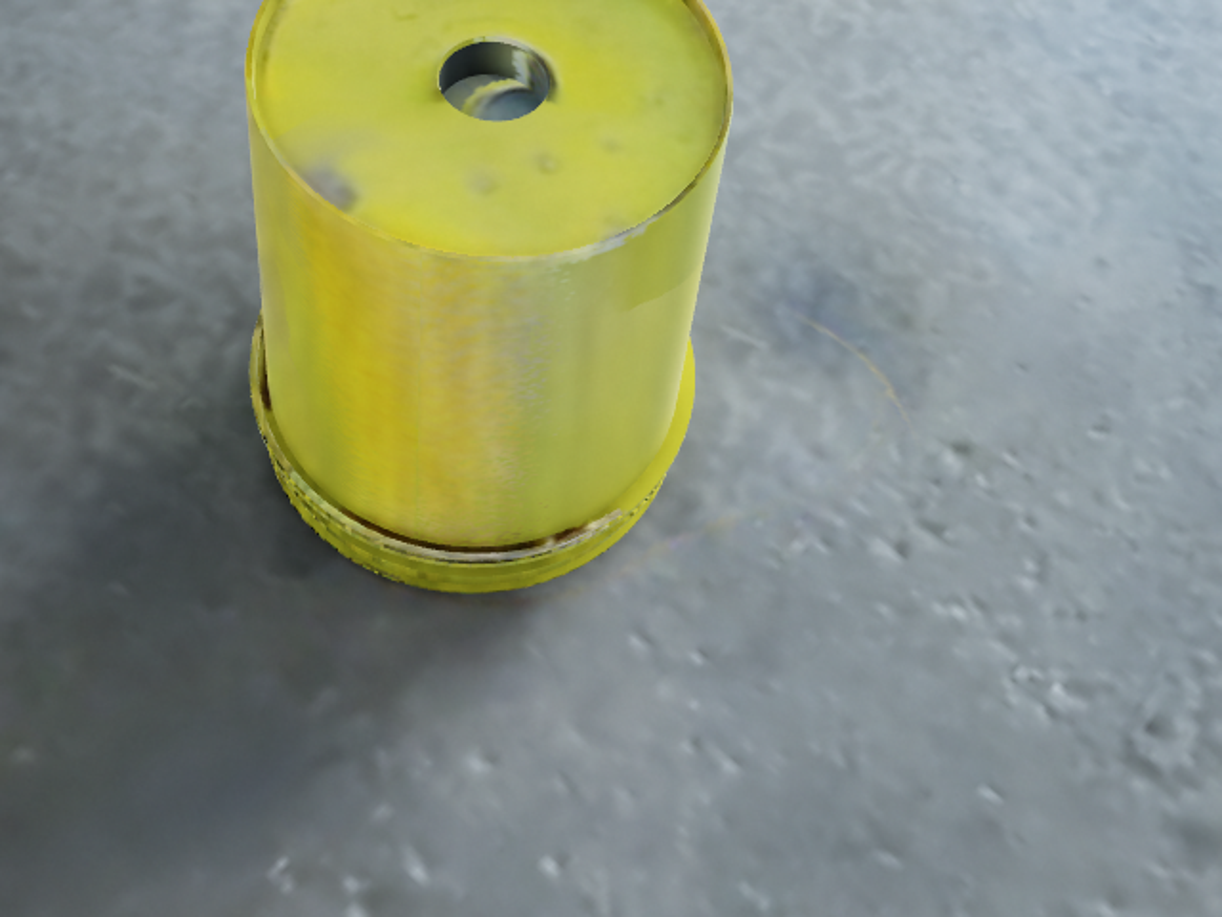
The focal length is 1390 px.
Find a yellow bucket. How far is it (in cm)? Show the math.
Pixel: (484, 369)
Edge pixels: (262, 297), (696, 297)
Apparent span = 696 − 262 = 434 px
Actual span ≈ 25.1 cm
Depth = focal length × actual span / apparent span = 1390 × 25.1 / 434 = 80.4 cm
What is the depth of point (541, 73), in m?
0.76
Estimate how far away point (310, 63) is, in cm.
72.8
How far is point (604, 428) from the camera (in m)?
0.84
